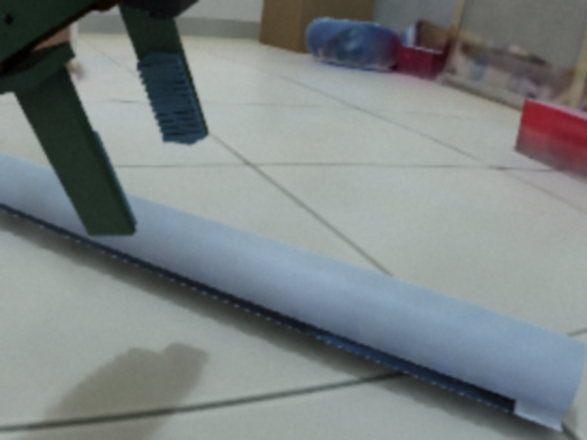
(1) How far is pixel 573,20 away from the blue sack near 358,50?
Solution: About 78.4 centimeters, straight-line.
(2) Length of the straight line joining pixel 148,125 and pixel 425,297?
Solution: I'd say 60.4 centimeters.
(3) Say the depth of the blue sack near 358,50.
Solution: Depth: 204.0 centimeters.
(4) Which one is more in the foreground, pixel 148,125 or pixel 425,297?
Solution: Pixel 425,297 is closer.
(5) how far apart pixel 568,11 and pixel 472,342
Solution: Around 158.1 centimeters.
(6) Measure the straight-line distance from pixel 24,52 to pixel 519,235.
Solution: Approximately 52.7 centimeters.
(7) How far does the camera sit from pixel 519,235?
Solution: 58.7 centimeters.
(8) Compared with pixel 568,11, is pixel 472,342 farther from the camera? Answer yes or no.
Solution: No.
